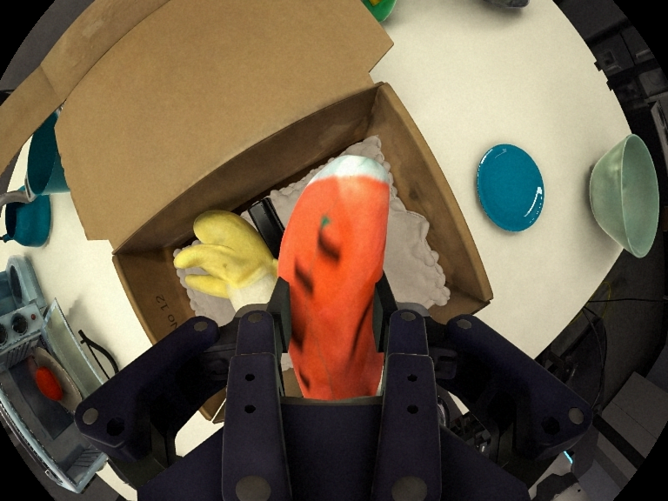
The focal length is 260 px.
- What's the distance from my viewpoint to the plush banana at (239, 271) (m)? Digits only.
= 0.182
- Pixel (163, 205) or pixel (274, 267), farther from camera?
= pixel (274, 267)
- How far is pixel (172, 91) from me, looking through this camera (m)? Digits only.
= 0.124
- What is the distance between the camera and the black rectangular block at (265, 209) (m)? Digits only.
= 0.204
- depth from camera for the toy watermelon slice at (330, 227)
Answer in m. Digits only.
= 0.095
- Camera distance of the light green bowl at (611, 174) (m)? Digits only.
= 0.171
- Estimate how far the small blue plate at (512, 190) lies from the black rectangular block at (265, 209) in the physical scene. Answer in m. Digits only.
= 0.264
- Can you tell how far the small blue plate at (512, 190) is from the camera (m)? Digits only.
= 0.240
